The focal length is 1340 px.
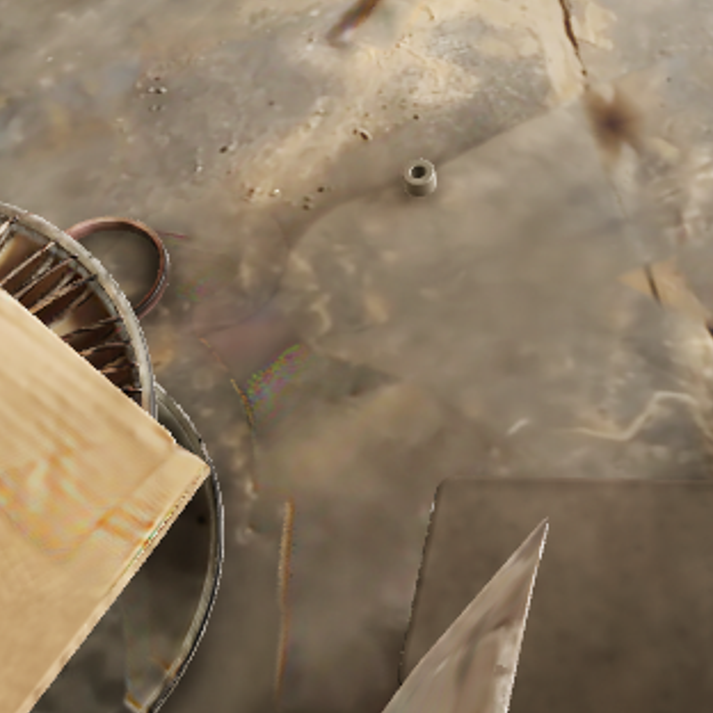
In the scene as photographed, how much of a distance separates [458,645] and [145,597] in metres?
0.30

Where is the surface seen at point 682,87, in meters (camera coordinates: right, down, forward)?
(0.177, -0.146, 0.710)

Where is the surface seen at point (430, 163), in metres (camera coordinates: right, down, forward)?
(0.040, -0.103, 0.710)

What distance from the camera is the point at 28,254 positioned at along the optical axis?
0.56m

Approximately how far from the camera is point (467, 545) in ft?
1.71

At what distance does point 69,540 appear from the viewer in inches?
18.36

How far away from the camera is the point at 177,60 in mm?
777

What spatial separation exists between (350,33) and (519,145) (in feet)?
0.43

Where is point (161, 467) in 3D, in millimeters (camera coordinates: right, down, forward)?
(-66, 38, 475)

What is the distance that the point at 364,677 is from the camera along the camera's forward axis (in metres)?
0.57

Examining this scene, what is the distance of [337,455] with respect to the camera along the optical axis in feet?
2.07

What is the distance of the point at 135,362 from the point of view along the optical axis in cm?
51.8

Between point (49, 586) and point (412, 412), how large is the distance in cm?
22.3

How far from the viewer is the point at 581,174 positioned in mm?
691

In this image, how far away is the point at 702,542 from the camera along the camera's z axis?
0.50 metres

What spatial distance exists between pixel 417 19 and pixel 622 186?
0.17 m

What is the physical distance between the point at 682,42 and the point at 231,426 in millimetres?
326
